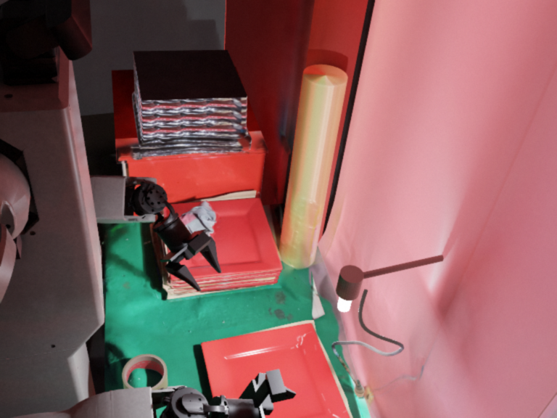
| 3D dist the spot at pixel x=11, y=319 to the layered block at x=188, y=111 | 60.3cm |
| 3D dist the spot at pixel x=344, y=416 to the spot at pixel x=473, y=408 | 36.9cm |
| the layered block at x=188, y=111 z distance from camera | 129.0cm |
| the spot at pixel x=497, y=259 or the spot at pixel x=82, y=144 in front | The spot at pixel x=497, y=259 |
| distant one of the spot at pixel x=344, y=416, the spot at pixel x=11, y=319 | The spot at pixel x=344, y=416 |
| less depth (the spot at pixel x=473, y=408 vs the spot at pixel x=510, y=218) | The spot at pixel x=510, y=218 |
